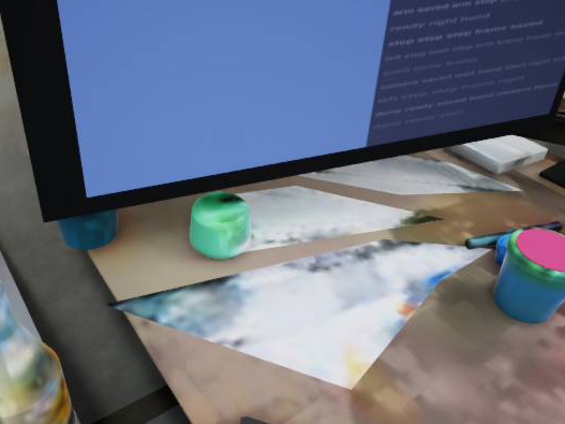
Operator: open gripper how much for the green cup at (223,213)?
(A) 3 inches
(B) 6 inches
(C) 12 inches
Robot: A
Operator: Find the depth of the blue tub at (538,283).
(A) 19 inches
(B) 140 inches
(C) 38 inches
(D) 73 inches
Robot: A
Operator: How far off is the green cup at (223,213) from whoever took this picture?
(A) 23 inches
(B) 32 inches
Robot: A
